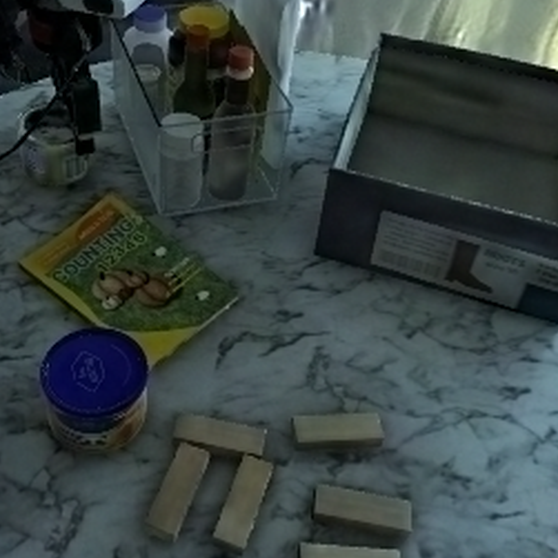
Query: How far does the spot at (x=447, y=185) lie from the point of view of this shot?
Result: 0.90 m
Query: how far between the wooden block at (x=163, y=516) and the clear organizer tray at (x=212, y=181)
Result: 0.37 m
Query: Checking: how far is the clear organizer tray at (x=212, y=181) from my camera right now?
Result: 0.79 m
